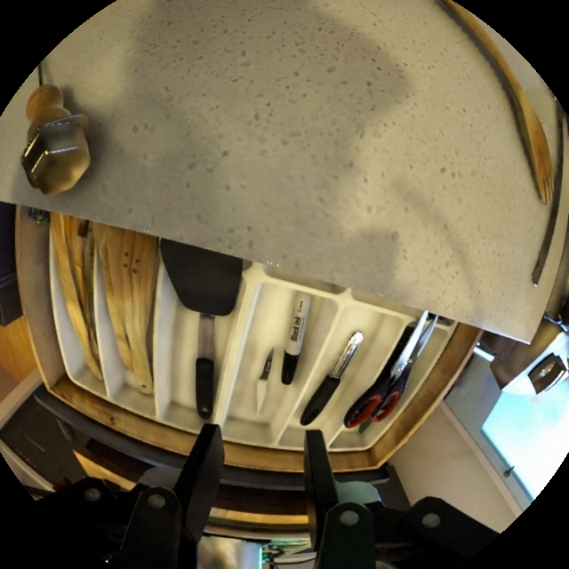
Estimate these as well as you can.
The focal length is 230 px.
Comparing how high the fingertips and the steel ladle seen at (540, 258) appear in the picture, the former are lower.
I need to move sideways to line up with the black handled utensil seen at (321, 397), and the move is 2.5 inches to the right.
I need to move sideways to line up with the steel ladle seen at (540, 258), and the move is 9.5 inches to the right.
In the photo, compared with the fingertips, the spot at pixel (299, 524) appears lower.
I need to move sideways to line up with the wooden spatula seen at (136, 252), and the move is 5.4 inches to the left.
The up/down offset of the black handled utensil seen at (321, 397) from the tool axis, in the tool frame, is 4.6 inches down.
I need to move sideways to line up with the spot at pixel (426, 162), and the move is 3.2 inches to the right.
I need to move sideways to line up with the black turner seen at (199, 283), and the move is 3.1 inches to the left.
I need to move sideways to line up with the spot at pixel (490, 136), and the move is 5.7 inches to the right.
